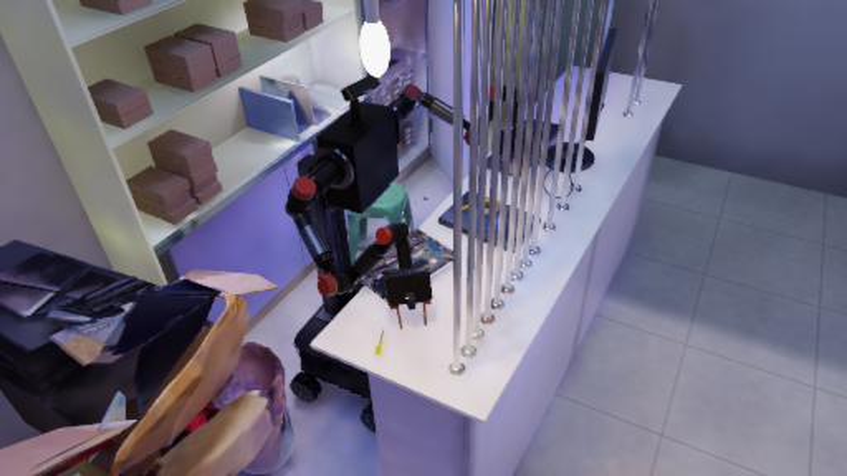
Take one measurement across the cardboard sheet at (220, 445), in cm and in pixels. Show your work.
Physical size ≈ 21.5 cm
Edges: (204, 425), (240, 470)
Apparent size = √((240 - 204)² + (470 - 425)²) = 58 px
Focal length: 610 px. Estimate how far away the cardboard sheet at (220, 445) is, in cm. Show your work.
Depth = focal length × physical size / apparent size = 610 × 21.5 / 58 = 226.1 cm
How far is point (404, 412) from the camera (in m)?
1.926
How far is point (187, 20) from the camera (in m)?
2.827
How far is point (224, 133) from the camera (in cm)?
323.5
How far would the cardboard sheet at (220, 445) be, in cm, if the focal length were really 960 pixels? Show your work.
Depth = focal length × physical size / apparent size = 960 × 21.5 / 58 = 355.9 cm
